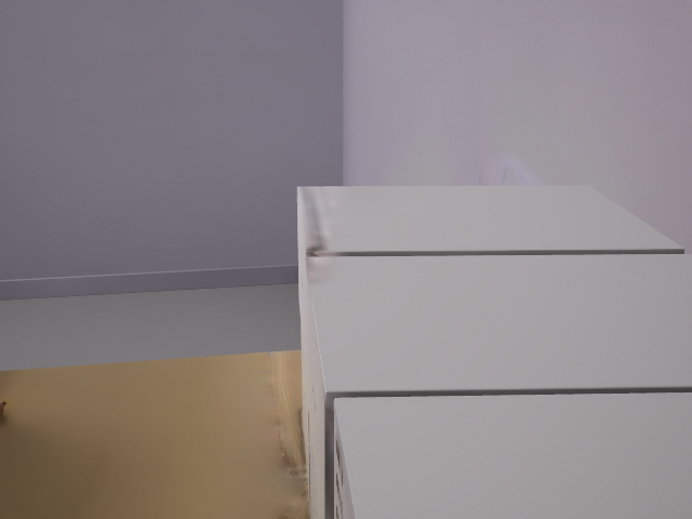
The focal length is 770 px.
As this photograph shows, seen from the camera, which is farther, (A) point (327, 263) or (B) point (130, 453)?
(B) point (130, 453)

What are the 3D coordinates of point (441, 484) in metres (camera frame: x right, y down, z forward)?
(0.026, 0.061, 0.211)

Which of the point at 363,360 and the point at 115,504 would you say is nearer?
the point at 363,360

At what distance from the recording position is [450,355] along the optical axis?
279 millimetres

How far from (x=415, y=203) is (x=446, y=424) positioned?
23.8 centimetres

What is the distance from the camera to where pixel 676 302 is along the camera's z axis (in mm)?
325

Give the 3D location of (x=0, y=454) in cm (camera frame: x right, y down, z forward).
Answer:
(-22.5, 12.7, 50.2)

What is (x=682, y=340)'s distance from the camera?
291mm

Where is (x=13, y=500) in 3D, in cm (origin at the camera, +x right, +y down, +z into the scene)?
(-19.7, 14.3, 45.8)

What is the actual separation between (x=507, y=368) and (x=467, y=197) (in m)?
0.219

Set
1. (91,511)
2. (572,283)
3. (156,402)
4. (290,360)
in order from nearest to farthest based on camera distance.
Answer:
(572,283)
(91,511)
(156,402)
(290,360)

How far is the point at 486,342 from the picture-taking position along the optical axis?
0.949 feet

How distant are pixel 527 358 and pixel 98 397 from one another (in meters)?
0.390

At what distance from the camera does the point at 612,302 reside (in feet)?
1.064

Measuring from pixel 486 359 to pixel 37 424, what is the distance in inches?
14.91

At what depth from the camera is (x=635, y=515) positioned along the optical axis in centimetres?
19.8

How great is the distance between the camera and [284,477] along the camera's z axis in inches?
18.89

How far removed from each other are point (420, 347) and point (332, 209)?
0.588ft

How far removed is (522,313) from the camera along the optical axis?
31.4 centimetres

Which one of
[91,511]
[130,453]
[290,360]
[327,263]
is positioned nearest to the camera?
[327,263]

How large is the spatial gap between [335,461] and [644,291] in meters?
0.164

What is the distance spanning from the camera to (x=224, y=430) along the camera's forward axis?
0.529m

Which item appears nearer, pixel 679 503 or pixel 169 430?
pixel 679 503
